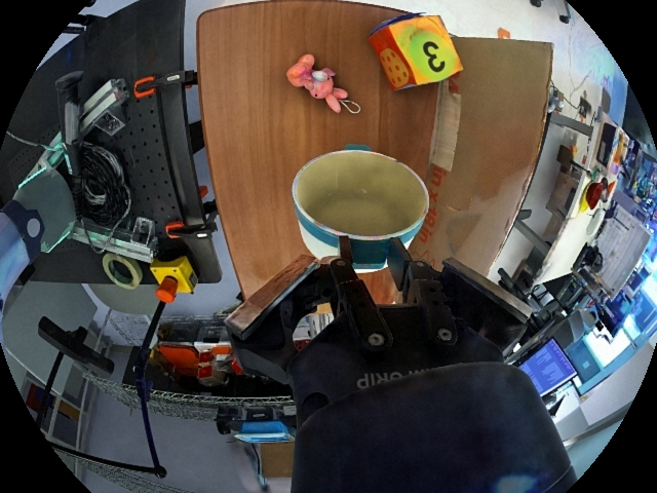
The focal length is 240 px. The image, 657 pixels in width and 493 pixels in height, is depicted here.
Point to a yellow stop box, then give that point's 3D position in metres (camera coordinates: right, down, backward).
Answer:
(179,275), at (-0.292, 0.057, -0.395)

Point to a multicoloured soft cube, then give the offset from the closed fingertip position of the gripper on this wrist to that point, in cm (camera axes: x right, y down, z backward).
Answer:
(429, 61), offset (8.3, -20.6, -1.8)

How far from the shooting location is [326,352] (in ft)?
0.24

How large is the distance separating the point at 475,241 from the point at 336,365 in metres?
0.34

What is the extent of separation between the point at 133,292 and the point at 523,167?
1.24m

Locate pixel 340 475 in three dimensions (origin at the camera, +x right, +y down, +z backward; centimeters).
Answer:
(0.2, 4.0, -2.8)

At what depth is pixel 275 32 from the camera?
0.21 metres

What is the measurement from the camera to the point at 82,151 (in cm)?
22.1

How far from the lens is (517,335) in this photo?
7.7cm

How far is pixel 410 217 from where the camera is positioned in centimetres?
24.1

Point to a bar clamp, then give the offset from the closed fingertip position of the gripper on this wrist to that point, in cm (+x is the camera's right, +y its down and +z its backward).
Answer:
(169, 78), offset (-24.5, -22.9, -4.2)

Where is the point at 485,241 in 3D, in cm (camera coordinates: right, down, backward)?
(23.2, -0.7, -29.7)

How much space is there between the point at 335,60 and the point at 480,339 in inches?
13.07

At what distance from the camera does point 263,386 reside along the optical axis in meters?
1.42

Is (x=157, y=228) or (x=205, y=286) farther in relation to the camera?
(x=205, y=286)

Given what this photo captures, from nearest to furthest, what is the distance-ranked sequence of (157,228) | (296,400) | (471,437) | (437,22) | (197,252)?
(471,437) → (296,400) → (437,22) → (157,228) → (197,252)

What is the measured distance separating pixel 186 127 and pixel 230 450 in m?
1.96

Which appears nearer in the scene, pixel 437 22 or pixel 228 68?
pixel 437 22

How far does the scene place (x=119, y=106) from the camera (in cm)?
22.5

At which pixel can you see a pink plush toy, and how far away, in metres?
[321, 77], 0.227 metres

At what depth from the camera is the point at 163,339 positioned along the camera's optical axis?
4.464ft
